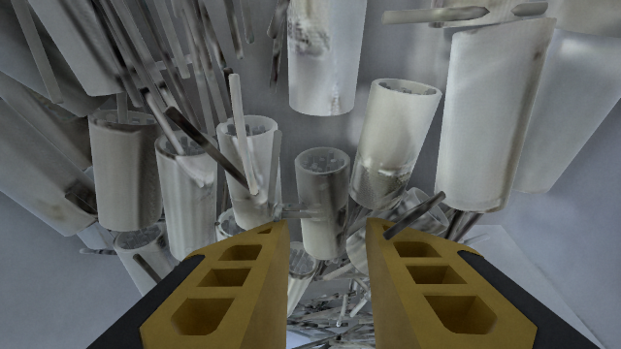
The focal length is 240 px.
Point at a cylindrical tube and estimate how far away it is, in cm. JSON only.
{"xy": [333, 174], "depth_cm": 7.9}
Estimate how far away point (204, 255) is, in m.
0.068
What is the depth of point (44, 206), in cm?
8.5
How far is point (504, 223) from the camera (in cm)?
11.1
